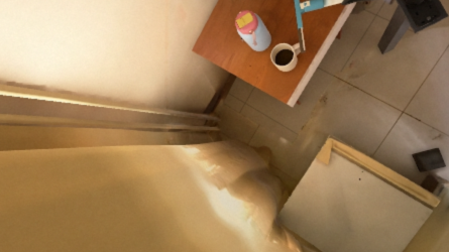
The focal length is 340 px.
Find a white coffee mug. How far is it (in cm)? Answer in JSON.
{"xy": [281, 55], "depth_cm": 122.4}
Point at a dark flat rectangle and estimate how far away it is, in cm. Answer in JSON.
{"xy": [428, 159], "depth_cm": 166.6}
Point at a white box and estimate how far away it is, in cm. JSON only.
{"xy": [356, 202], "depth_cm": 135.4}
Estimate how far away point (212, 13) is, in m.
1.349
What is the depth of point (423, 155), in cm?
167.3
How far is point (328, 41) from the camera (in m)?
1.261
